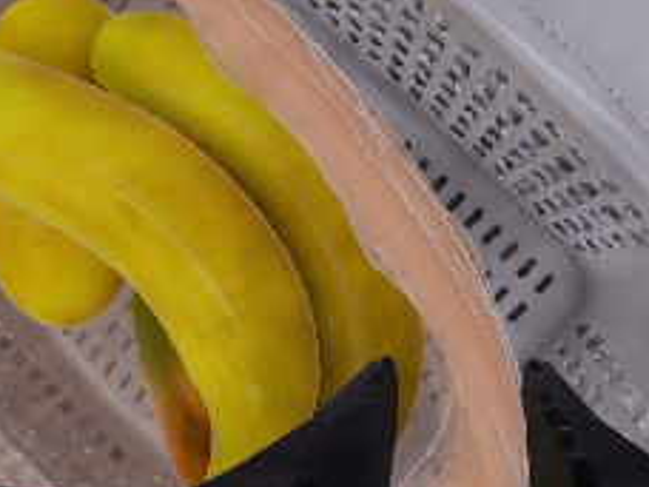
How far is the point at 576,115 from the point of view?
0.546ft

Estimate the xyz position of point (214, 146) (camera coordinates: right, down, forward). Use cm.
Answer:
(-3.0, -2.6, 19.3)

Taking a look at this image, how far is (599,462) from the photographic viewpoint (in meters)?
0.082

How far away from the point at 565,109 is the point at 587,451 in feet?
0.345

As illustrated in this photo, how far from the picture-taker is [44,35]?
0.212 metres

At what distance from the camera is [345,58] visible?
27.6cm

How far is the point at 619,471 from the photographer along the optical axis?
79 millimetres

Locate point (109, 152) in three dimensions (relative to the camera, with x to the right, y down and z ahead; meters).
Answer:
(-0.053, -0.022, 0.168)

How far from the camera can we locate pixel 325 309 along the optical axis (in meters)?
0.189

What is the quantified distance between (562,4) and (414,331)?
154 mm

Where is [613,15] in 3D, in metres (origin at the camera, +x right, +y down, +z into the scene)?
(0.111, -0.093, 0.258)

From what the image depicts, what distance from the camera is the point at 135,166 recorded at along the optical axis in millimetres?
168

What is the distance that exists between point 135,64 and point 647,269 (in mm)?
167

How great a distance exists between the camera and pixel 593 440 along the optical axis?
0.296 ft

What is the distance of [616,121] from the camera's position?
0.537 ft
